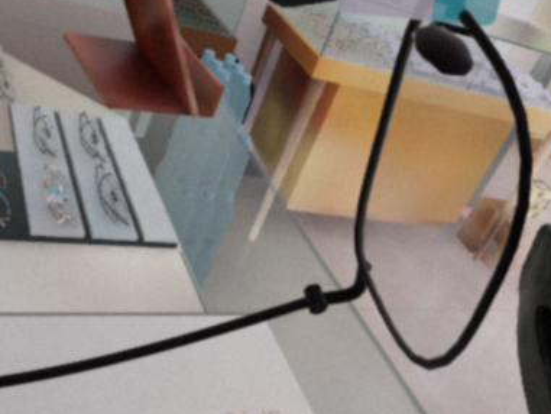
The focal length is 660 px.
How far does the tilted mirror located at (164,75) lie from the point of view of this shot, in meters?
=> about 0.798 meters
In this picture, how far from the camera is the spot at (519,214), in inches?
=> about 2.8 inches
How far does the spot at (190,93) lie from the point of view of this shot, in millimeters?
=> about 726 millimeters
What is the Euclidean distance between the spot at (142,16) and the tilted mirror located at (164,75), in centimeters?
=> about 7.5 centimeters
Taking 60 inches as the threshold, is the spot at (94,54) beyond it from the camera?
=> no
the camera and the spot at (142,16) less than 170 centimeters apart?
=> yes
